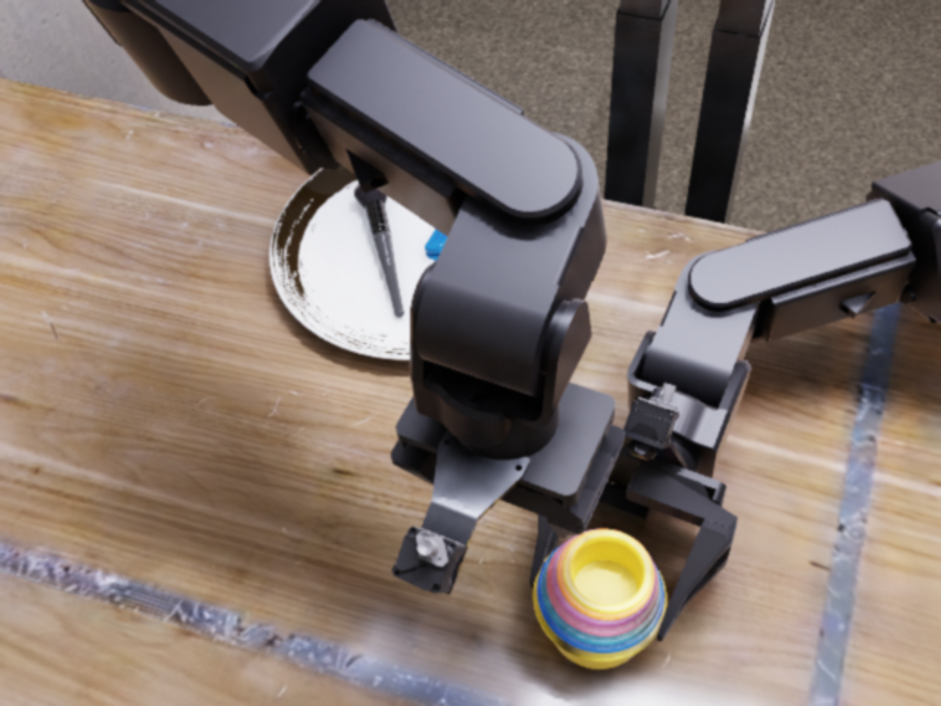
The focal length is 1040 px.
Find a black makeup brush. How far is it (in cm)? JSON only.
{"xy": [368, 200], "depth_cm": 91.6}
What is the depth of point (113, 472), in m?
0.79
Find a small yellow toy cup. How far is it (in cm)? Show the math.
Location: (603, 555)
Opposite edges: (563, 572), (652, 572)
Apparent span = 652 − 563 = 89 px
True span ≈ 5.4 cm
Depth = focal length × true span ÷ apparent span = 1040 × 5.4 ÷ 89 = 63.1 cm
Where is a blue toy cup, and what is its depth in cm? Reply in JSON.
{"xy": [634, 642], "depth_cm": 63.5}
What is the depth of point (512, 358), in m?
0.45
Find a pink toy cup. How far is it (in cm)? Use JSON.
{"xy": [609, 631], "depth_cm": 62.8}
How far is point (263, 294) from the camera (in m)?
0.89
